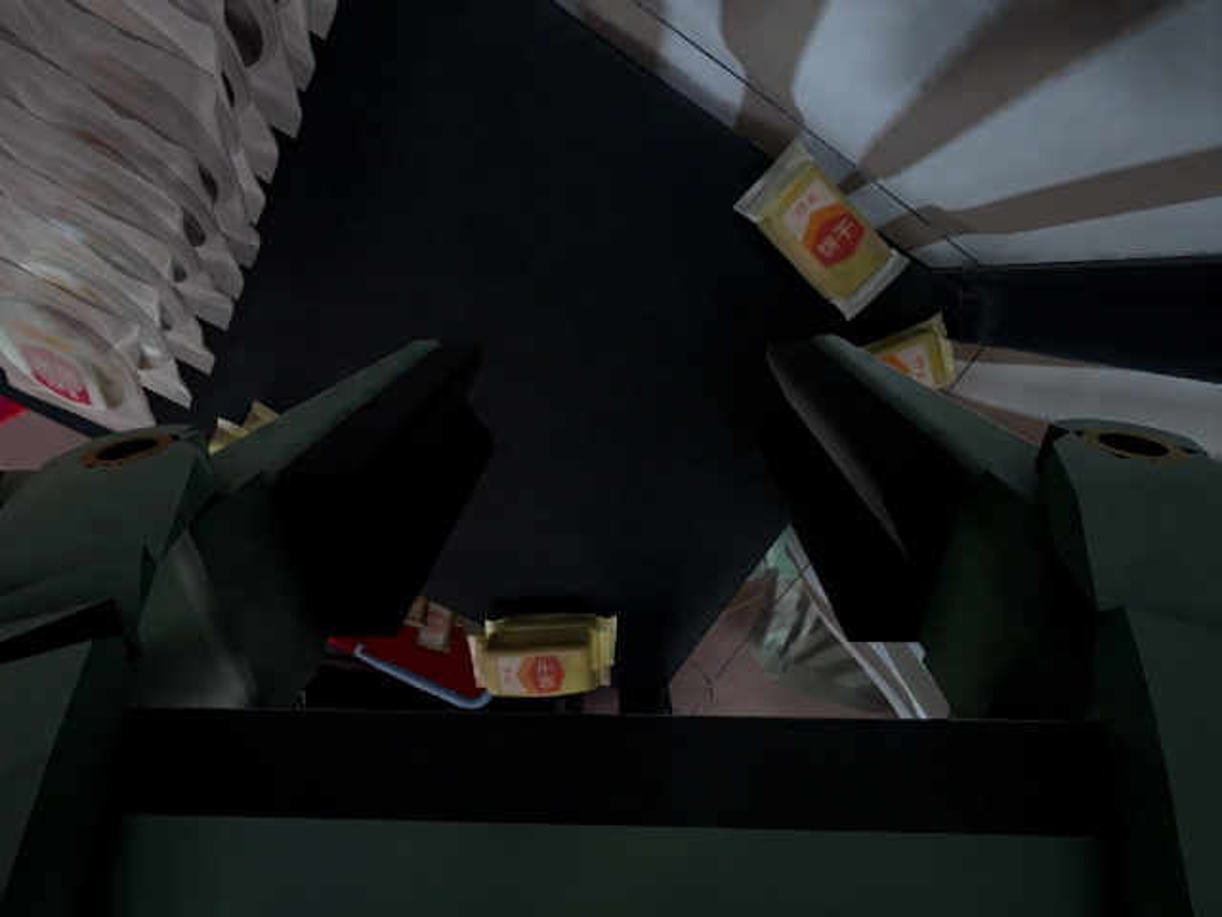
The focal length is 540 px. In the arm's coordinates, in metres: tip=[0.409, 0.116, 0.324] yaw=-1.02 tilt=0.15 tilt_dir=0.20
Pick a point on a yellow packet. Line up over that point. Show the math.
Yellow packet: pixel (848, 270)
Where the gripper would land: (609, 317)
Error right in the picture ~ 0.129 m
Error up in the picture ~ 0.025 m
Picture right, in the arm's axes = (cos(yaw), sin(yaw)) = (cos(-1.02), sin(-1.02)) = (0.523, -0.852)
Picture up, in the arm's axes = (-sin(yaw), cos(yaw)) = (0.852, 0.523)
Move = error right * picture right + error up * picture up = 0.129 * (0.523, -0.852) + 0.025 * (0.852, 0.523) = (0.089, -0.097) m
Target = tip + move = (0.409, 0.116) + (0.089, -0.097) = (0.498, 0.019) m
Length of the move = sqrt(0.089**2 + (-0.097)**2) = 0.132 m
Lined up already (within 0.02 m)? 0.132 >= 0.02, so no
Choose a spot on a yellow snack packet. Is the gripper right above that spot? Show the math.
Yellow snack packet: pixel (512, 621)
Where the gripper would land: (609, 317)
Error right in the picture ~ -0.069 m
Error up in the picture ~ -0.202 m
Picture right, in the arm's axes = (cos(yaw), sin(yaw)) = (cos(-1.02), sin(-1.02)) = (0.523, -0.852)
Picture up, in the arm's axes = (-sin(yaw), cos(yaw)) = (0.852, 0.523)
Move = error right * picture right + error up * picture up = -0.069 * (0.523, -0.852) + (-0.202) * (0.852, 0.523) = (-0.208, -0.047) m
Target = tip + move = (0.409, 0.116) + (-0.208, -0.047) = (0.201, 0.069) m
Length of the move = sqrt((-0.208)**2 + (-0.047)**2) = 0.213 m
Lined up (within 0.02 m)? 0.213 >= 0.02, so no
